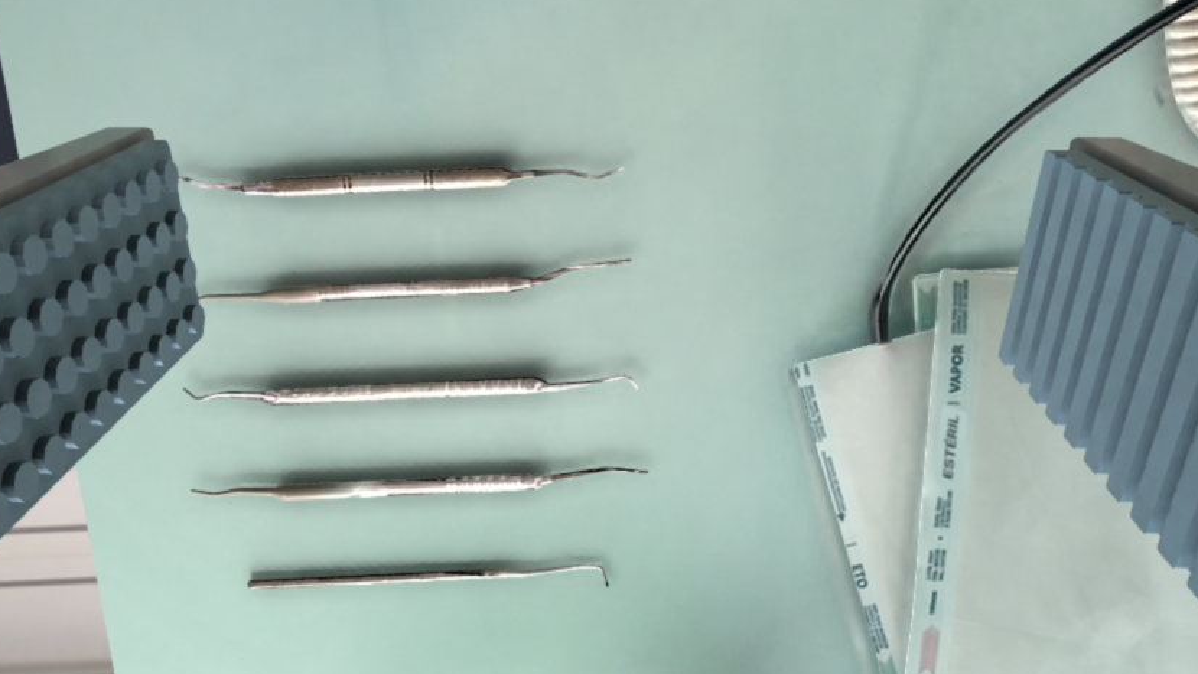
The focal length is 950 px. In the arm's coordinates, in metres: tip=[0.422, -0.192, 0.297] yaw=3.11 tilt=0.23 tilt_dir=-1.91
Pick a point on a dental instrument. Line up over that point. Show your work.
Dental instrument: at (461, 176)
Going straight down, the gripper lands at: (566, 168)
Offset right in the picture ~ -0.039 m
Offset up in the picture ~ -0.003 m
Picture right, in the arm's axes = (cos(yaw), sin(yaw)) = (cos(3.11), sin(3.11)) = (-1.000, 0.032)
Picture up, in the arm's axes = (-sin(yaw), cos(yaw)) = (-0.032, -1.000)
Move = offset right * picture right + offset up * picture up = -0.039 * (-1.000, 0.032) + (-0.003) * (-0.032, -1.000) = (0.039, 0.002) m
Target = tip + move = (0.422, -0.192) + (0.039, 0.002) = (0.461, -0.190) m
Distance to move = sqrt(0.039**2 + 0.002**2) = 0.039 m
Lined up to begin with (within 0.02 m)? 0.039 >= 0.02, so no
